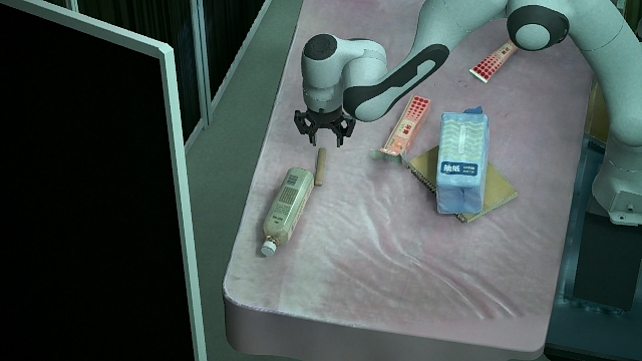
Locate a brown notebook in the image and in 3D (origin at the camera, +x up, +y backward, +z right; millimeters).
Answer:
[496, 197], at (-37, -4333, 387)

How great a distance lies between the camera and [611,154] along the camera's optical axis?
419.9 centimetres

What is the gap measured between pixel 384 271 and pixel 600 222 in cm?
50.4

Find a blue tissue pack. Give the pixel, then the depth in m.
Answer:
(460, 198), 4.273 m

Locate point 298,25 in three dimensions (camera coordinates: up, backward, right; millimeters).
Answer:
(370, -4677, -54)

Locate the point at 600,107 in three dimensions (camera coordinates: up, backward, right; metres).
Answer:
(0.183, -4.936, 0.704)

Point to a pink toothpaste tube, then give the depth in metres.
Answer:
[480, 71], 4.568 metres

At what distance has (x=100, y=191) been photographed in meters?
3.696

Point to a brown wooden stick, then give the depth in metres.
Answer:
(320, 171), 4.383 metres

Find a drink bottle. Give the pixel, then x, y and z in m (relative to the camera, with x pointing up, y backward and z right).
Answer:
(276, 217), at (-0.079, -4.249, -0.097)

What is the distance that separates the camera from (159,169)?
139.82 inches

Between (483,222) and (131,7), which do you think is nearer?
(483,222)

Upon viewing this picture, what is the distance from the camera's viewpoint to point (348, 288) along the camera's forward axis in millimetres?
4203

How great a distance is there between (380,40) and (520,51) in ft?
1.083

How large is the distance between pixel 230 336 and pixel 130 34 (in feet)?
3.790

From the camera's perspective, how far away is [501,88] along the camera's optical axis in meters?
4.546

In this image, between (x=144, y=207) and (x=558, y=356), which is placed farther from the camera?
(x=558, y=356)

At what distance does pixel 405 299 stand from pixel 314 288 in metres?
0.197

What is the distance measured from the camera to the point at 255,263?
4247 mm

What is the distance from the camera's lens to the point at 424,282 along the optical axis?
421.1 cm

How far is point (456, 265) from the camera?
4.237 metres

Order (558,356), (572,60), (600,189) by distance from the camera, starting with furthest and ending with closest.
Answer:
1. (558,356)
2. (572,60)
3. (600,189)
